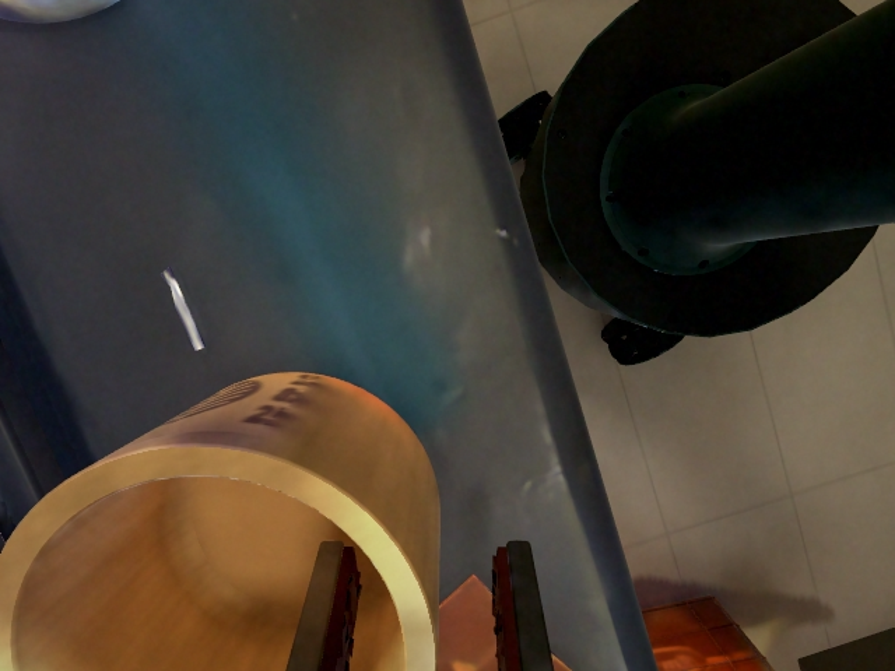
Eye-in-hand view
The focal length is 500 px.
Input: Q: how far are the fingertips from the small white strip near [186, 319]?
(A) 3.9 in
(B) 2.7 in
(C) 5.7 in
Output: A
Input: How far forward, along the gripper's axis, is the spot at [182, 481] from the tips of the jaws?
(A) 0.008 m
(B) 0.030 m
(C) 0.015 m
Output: B
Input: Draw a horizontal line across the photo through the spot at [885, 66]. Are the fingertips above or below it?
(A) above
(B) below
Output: B
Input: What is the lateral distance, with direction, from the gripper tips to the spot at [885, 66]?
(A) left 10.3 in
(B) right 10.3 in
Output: B
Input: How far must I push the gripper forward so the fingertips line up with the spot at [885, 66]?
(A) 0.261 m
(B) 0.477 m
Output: A
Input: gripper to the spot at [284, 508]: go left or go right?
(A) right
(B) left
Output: B
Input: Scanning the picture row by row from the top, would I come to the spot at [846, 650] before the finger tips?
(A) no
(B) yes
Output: A
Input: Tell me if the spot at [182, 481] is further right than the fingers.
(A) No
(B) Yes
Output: A
